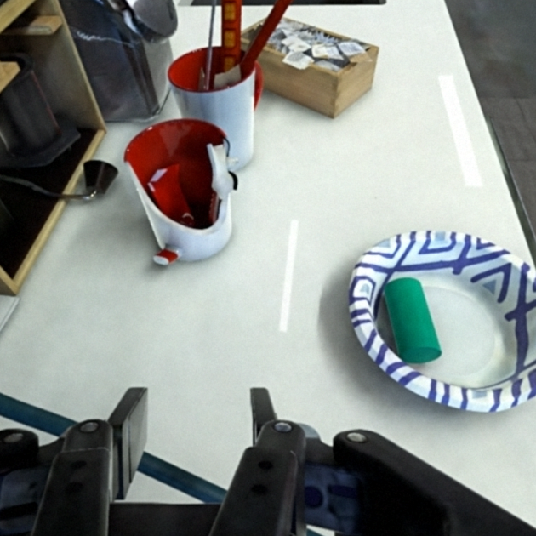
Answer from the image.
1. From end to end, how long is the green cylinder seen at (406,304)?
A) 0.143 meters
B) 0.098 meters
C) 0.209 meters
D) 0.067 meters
D) 0.067 meters
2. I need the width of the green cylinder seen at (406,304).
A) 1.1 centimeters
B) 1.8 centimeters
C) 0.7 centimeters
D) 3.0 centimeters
D) 3.0 centimeters
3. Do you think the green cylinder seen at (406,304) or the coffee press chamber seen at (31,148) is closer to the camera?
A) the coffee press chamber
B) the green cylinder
B) the green cylinder
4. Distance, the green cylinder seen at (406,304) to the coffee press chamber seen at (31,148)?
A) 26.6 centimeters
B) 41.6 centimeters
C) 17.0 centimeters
B) 41.6 centimeters
